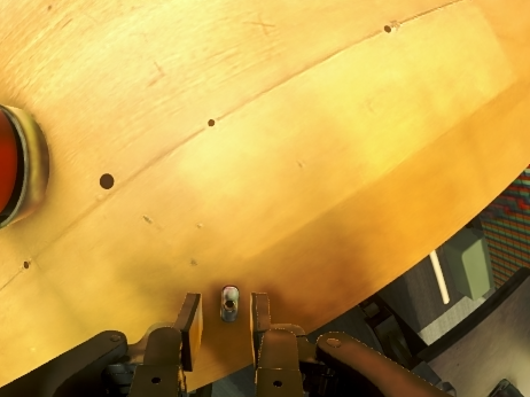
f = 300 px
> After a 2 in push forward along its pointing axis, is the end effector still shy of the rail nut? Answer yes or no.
No.
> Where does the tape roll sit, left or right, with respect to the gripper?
Left.
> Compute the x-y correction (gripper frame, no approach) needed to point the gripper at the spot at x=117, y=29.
2.6 in to the left; 6.1 in up.
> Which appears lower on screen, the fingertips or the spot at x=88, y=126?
The fingertips.
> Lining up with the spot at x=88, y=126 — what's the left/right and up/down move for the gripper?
3.2 in to the left; 3.8 in up.
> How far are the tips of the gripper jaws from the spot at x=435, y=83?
7.5 in.
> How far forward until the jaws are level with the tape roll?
0.5 in.
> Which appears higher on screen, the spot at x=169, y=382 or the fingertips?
The fingertips.
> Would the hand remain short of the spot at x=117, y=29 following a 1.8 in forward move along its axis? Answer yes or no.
No.
